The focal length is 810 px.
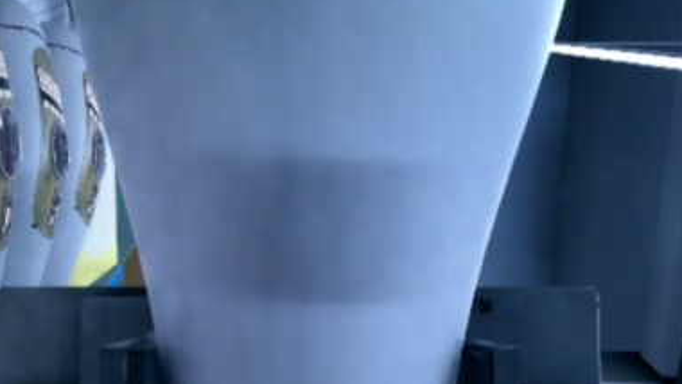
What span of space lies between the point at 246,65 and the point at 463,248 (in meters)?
0.043

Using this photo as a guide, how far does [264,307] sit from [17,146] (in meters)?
0.222

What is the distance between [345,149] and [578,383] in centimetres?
14.4

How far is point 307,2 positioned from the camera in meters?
0.097

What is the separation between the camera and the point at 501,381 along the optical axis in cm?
12.5

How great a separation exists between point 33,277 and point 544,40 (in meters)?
0.291

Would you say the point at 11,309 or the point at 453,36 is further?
the point at 11,309

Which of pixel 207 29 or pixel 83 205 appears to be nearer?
pixel 207 29

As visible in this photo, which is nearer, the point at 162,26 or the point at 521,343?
the point at 162,26

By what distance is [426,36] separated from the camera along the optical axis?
10.2 cm

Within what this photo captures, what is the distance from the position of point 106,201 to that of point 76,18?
0.630 meters

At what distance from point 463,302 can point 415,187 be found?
0.025 meters

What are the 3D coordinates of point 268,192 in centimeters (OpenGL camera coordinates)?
(-1.0, 0.0, -10.8)

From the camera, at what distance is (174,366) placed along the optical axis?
124 millimetres

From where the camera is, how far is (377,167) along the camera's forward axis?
0.354 ft

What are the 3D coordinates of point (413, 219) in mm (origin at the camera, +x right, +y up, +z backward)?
(10, -4, -113)

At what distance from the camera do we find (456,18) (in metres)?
0.103

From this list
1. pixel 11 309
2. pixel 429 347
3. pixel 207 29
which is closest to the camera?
pixel 207 29

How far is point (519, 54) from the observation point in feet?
0.368

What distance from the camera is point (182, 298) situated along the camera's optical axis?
0.389 ft

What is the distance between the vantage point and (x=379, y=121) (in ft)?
0.345

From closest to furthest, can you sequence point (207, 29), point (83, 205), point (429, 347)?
point (207, 29)
point (429, 347)
point (83, 205)

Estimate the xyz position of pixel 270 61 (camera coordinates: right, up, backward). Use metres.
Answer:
(-0.009, 0.016, -0.101)
